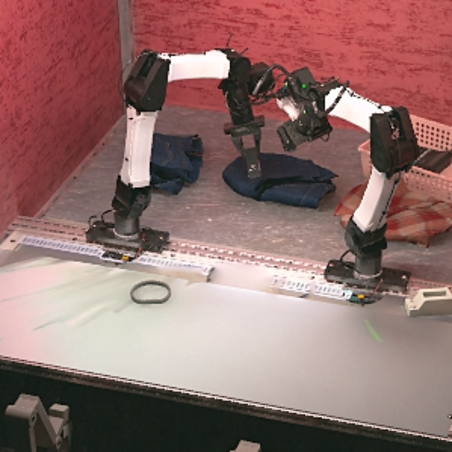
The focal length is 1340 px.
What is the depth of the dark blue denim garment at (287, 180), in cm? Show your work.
Actual span ≈ 30.6 cm
Edge pixels: (222, 171), (336, 187)
Apparent span = √((336 - 222)² + (187 - 171)²) = 115 px
Depth = focal length · actual span / apparent span = 1340 · 30.6 / 115 = 356.6 cm
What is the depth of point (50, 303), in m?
3.10
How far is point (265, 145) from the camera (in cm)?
376.6
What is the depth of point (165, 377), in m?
2.87
